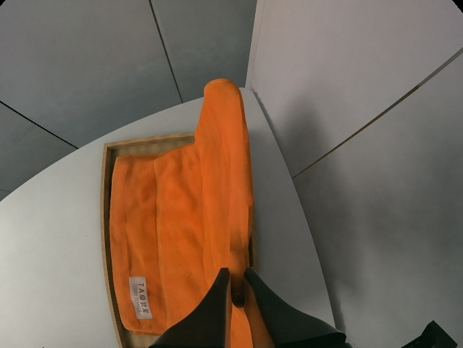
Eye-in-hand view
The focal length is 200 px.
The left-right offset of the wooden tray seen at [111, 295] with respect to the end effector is 0.212 m to the left.
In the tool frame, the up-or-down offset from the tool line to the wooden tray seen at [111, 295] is 0.164 m down.
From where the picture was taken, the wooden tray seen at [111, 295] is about 0.293 m away.
